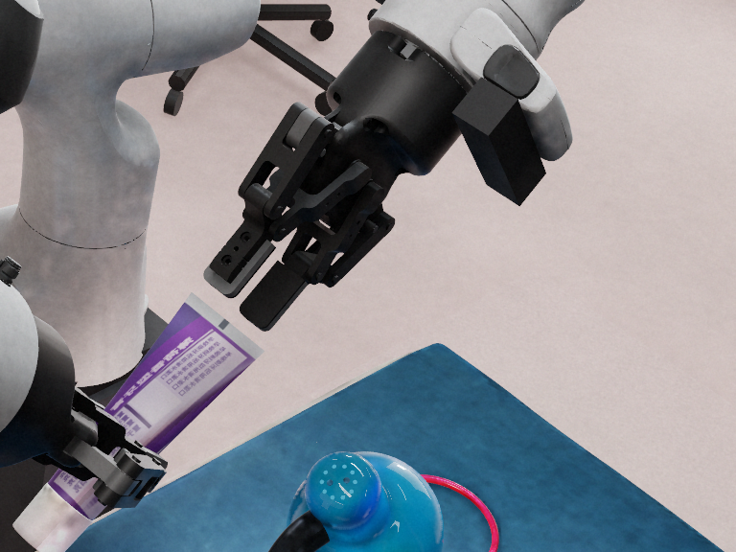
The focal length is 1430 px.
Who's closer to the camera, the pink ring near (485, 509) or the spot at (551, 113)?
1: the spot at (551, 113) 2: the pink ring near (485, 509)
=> 1: the spot at (551, 113)
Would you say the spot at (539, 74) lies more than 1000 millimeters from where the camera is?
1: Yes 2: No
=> 2: No
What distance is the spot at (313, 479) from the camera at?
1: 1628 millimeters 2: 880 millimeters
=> 2: 880 millimeters
